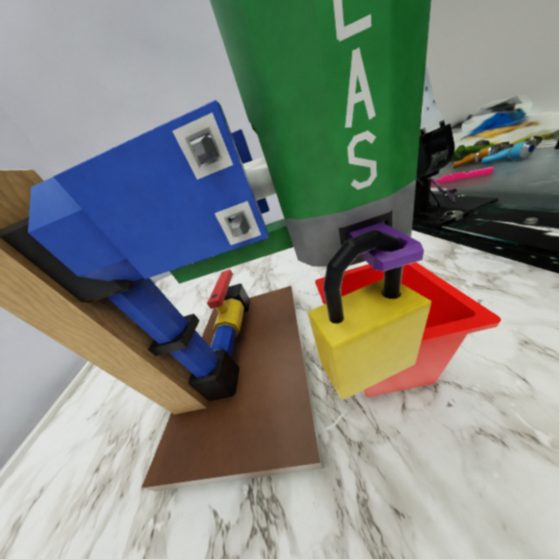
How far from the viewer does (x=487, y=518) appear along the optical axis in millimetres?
104

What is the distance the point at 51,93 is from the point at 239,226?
2.396 ft

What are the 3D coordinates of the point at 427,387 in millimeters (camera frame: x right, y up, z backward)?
(133, -97, -160)

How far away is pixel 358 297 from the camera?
7.9cm

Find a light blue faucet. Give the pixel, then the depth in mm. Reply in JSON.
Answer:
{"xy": [516, 150], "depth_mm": 474}

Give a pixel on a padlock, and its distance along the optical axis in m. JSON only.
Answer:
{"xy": [366, 348], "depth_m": 0.070}

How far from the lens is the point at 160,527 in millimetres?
143

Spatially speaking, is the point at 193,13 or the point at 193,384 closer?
the point at 193,384

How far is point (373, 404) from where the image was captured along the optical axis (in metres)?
0.162

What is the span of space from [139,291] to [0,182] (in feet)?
0.270

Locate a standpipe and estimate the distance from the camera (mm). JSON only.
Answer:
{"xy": [144, 229], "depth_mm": 77}

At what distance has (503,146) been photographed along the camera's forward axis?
54.5 centimetres

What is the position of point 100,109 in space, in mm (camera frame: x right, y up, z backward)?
(-440, 416, -435)

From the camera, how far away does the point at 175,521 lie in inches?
5.61

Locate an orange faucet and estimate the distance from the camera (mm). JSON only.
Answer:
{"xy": [488, 152], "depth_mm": 527}

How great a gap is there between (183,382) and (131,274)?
0.394 feet

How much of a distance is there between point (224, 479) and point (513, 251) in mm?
441

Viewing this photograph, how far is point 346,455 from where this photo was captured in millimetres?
142

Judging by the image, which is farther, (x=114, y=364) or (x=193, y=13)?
(x=193, y=13)

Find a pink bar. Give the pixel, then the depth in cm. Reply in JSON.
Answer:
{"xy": [478, 171], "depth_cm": 47.9}

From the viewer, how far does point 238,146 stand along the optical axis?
4.20 inches

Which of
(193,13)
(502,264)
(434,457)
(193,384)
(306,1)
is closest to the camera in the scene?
(306,1)
